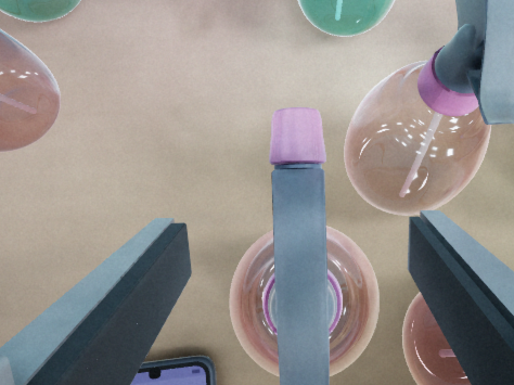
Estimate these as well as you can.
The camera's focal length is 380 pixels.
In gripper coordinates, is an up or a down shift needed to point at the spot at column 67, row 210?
down
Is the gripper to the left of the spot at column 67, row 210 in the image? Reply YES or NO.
NO
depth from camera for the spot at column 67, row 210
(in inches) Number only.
11.5
